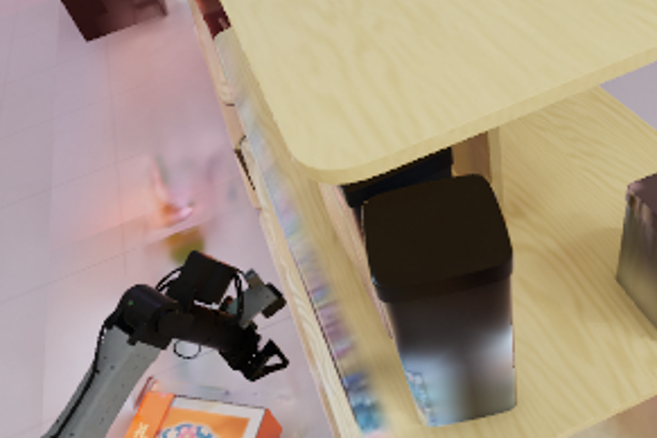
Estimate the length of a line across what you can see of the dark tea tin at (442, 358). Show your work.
True size ≈ 11.1 cm
Edge pixels: (402, 367), (514, 343)
Apparent size = sqrt((514 - 402)^2 + (367 - 343)^2) = 115 px
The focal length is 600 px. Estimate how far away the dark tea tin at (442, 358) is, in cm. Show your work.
Depth = focal length * true size / apparent size = 600 * 11.1 / 115 = 57.9 cm
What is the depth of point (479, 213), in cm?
51.5
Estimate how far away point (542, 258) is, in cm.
79.9
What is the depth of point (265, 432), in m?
1.429
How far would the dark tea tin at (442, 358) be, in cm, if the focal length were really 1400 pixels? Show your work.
Depth = focal length * true size / apparent size = 1400 * 11.1 / 115 = 135.1 cm
